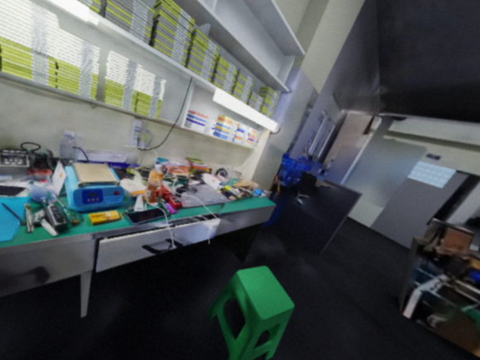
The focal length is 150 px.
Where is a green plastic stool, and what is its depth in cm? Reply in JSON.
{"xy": [265, 299], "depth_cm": 89.6}
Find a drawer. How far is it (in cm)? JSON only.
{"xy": [189, 231], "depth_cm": 81.8}
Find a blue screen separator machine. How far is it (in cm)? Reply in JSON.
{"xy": [91, 183], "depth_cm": 64.1}
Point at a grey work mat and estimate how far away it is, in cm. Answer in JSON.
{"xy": [201, 195], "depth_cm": 108.8}
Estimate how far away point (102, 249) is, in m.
0.556
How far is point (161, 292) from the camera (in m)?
1.165
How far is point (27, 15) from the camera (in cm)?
51.1
